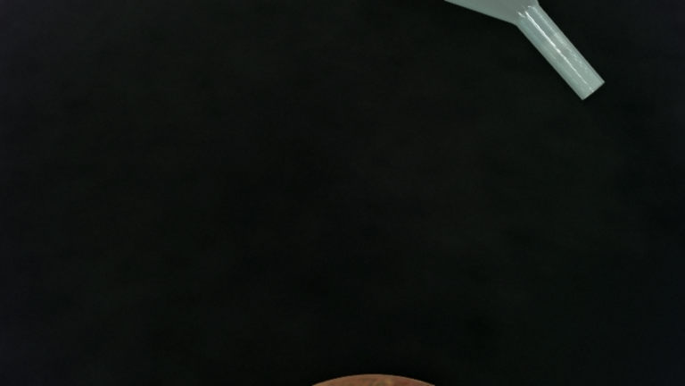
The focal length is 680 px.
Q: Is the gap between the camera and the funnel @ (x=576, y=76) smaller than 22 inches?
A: yes
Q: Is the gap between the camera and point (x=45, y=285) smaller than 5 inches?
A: no
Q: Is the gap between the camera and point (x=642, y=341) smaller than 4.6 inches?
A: no
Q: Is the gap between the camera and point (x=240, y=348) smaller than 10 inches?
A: yes
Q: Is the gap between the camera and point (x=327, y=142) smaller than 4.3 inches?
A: no
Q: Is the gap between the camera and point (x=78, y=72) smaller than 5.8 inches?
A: no
